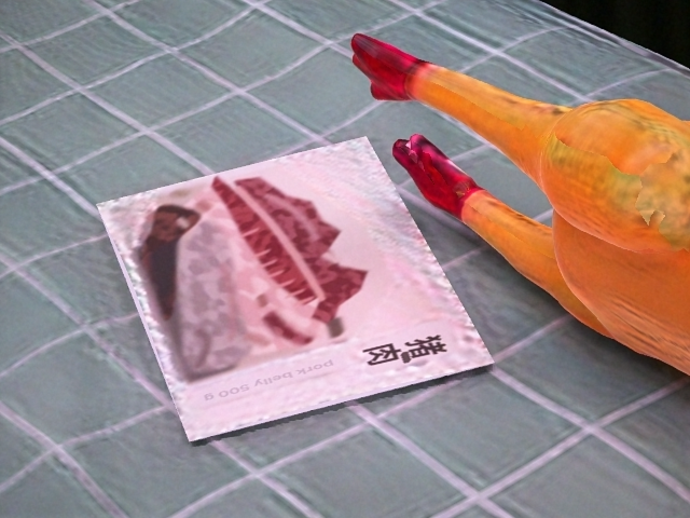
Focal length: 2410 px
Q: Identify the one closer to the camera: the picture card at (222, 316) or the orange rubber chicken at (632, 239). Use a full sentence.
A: Between the picture card at (222, 316) and the orange rubber chicken at (632, 239), the lens is nearest to the orange rubber chicken.
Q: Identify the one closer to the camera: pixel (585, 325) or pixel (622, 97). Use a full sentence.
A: Between pixel (585, 325) and pixel (622, 97), the lens is nearest to pixel (585, 325).
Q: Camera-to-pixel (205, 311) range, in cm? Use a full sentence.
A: The depth at pixel (205, 311) is 72.3 cm.
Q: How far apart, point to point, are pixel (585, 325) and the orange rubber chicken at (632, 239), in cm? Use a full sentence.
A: A straight line from pixel (585, 325) to the orange rubber chicken at (632, 239) would be 8.0 cm long.
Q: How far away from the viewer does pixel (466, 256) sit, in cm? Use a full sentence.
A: Relative to the camera, pixel (466, 256) sits at a depth of 73.4 cm.
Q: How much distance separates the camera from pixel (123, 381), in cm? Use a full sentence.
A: The distance from the camera to pixel (123, 381) is 69.8 cm.
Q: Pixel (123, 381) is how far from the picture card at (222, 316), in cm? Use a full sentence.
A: The estimated distance from pixel (123, 381) to the picture card at (222, 316) is 3.9 cm.
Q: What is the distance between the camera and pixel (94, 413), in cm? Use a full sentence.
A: As far as I can tell, pixel (94, 413) is 68.6 cm from the camera.
